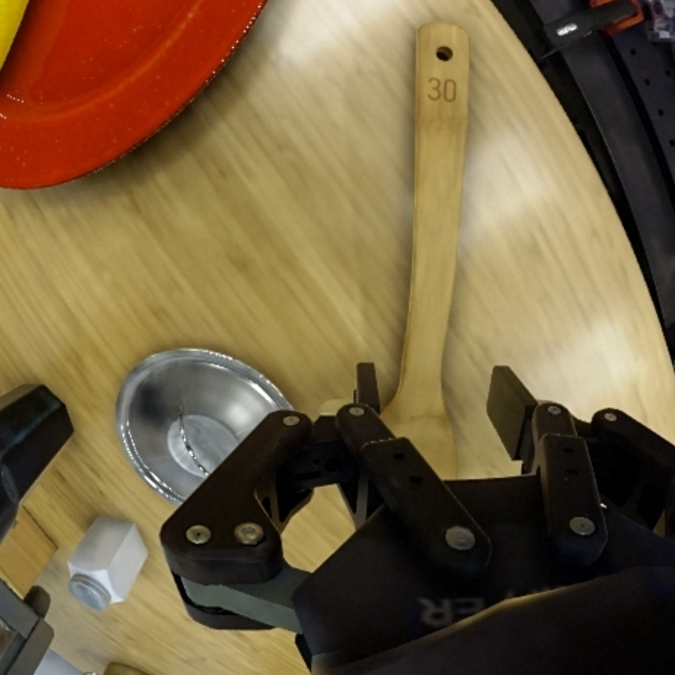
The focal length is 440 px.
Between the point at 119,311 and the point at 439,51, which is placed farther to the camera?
the point at 119,311

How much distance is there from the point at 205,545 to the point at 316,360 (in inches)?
6.15

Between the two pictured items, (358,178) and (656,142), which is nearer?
(358,178)

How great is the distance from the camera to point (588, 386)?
0.737 ft

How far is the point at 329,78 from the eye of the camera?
17.8 cm

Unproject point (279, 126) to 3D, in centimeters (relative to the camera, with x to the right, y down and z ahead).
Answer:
(-2.8, -9.9, 18.7)

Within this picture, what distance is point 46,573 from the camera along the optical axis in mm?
324

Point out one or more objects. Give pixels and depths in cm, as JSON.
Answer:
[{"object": "wooden slotted spatula", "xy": [418, 380], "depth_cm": 21.5}, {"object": "salt shaker", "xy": [92, 564], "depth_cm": 23.4}]

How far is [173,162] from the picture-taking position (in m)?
0.20

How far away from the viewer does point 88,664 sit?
39.7 cm

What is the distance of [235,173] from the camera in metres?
0.20

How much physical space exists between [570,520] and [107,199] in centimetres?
23.9

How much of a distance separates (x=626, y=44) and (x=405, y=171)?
8.86 inches

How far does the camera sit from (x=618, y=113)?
248mm

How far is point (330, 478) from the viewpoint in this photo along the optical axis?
0.12m

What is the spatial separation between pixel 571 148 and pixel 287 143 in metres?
0.14

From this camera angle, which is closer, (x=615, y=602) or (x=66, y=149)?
(x=615, y=602)

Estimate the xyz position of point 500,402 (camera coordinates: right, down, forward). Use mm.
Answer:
(61, 25, 154)
